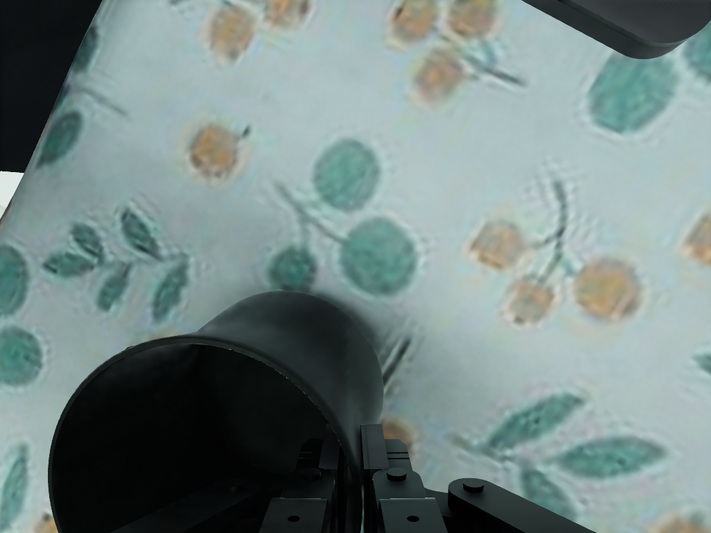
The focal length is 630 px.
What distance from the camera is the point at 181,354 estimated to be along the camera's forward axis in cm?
23.2

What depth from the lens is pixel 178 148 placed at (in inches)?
11.46

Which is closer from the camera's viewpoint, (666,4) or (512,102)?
(666,4)

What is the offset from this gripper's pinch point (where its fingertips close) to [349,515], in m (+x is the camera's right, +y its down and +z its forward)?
(-0.001, 0.011, -0.014)

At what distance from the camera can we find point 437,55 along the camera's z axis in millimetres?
270

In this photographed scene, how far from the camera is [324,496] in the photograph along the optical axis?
0.486 ft

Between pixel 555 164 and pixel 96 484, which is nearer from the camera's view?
pixel 96 484

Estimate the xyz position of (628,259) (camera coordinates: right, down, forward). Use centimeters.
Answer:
(11.4, -0.3, 26.6)

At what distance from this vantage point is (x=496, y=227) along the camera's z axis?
10.74 inches

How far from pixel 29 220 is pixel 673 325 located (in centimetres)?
29.6

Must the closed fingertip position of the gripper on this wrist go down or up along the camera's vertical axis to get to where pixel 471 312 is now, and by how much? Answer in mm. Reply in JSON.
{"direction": "up", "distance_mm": 40}

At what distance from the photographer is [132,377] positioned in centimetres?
19.7

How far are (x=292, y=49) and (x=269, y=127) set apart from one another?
1.38 inches

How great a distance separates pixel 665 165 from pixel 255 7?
0.187 metres

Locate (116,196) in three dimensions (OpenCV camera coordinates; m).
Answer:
(-0.112, -0.033, 0.298)

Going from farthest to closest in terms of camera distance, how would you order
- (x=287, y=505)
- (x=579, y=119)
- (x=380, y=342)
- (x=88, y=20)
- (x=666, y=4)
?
1. (x=88, y=20)
2. (x=380, y=342)
3. (x=579, y=119)
4. (x=287, y=505)
5. (x=666, y=4)

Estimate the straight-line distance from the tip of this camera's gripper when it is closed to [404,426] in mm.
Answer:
94

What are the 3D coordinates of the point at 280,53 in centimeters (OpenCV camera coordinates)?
(-3.3, -9.4, 28.0)

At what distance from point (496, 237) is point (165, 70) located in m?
0.167

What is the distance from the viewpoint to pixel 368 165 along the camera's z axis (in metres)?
0.279

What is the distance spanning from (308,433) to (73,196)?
0.518 feet

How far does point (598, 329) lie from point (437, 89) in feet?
0.404

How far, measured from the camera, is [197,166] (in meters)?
0.291

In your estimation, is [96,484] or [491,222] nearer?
[96,484]

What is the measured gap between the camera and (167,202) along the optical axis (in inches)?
11.59

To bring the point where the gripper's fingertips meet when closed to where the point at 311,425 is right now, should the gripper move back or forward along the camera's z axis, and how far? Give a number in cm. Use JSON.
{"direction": "forward", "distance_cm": 6.9}

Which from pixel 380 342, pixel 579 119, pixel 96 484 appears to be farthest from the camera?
pixel 380 342
